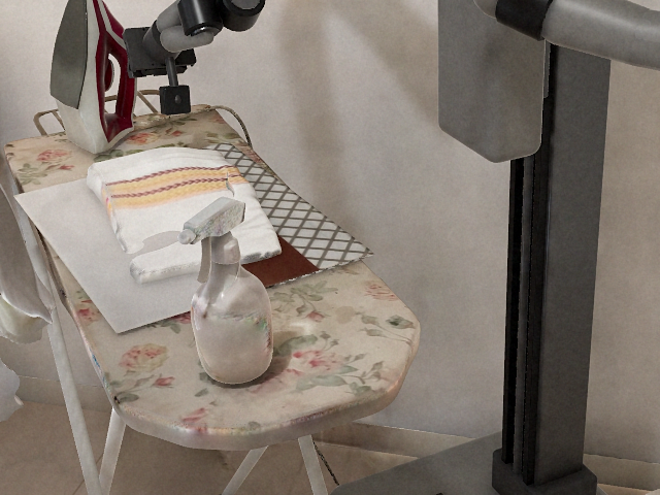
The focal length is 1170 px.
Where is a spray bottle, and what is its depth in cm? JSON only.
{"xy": [236, 325], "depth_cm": 120.6}
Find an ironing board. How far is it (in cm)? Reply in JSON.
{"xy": [317, 361], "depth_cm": 129.4}
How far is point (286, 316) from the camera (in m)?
1.385
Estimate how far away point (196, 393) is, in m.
1.254
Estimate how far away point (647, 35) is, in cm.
134.8
